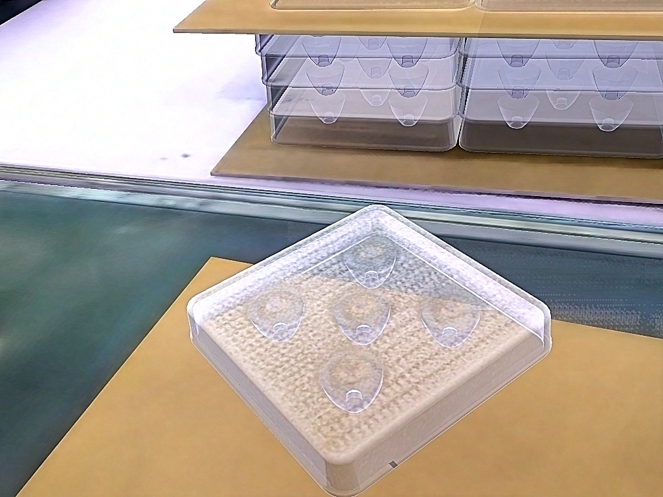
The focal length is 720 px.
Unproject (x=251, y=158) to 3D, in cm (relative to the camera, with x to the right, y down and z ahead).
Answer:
(-4.3, -4.9, 38.9)

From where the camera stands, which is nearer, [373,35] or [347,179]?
[373,35]

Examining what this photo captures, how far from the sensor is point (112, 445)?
24.6 cm

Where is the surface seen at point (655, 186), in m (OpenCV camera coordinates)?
(0.150, -0.029, 0.331)

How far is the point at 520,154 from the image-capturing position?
364 millimetres

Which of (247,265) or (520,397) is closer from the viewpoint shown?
(520,397)

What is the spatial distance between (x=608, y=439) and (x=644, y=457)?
0.012 m

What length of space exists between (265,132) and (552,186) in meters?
0.164

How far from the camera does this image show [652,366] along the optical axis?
0.252 meters

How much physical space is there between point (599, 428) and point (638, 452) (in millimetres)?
14

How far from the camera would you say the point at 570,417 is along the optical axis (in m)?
0.238

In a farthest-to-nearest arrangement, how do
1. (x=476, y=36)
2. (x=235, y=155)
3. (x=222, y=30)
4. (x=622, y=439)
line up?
(x=235, y=155) > (x=222, y=30) > (x=476, y=36) > (x=622, y=439)

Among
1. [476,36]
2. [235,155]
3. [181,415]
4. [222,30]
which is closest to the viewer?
[181,415]

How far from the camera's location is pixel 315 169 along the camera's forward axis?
0.373 metres

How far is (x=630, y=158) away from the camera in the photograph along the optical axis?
0.351 metres

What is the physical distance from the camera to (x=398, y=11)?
0.343 meters

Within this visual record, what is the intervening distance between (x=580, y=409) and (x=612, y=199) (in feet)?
0.410

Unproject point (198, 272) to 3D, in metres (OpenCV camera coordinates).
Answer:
(-0.059, 0.011, 0.318)

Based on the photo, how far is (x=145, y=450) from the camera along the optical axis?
243 millimetres

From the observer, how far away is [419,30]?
323 mm

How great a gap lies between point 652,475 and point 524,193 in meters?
0.154

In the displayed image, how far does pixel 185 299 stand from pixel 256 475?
97 mm

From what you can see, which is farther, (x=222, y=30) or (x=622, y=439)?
(x=222, y=30)
